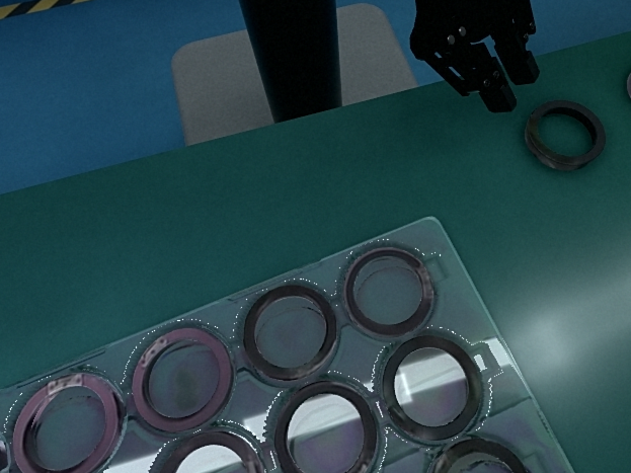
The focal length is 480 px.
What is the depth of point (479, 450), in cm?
26.2
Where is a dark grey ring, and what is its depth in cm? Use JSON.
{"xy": [536, 115], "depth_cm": 35.9}
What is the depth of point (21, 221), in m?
0.334
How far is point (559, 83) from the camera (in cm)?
38.6
